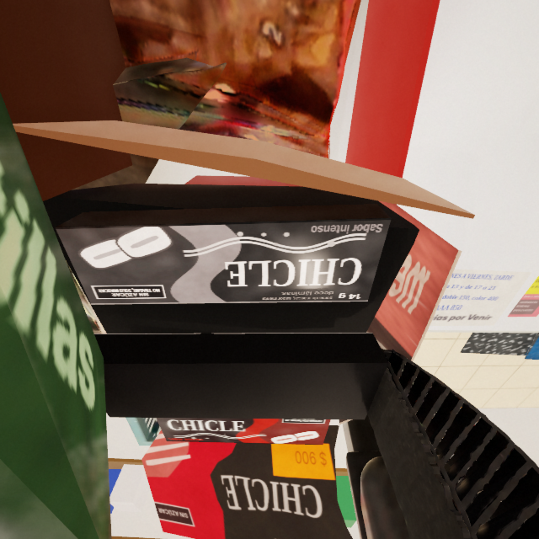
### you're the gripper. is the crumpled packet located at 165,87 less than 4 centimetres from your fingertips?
no

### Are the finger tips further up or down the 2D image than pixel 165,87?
down

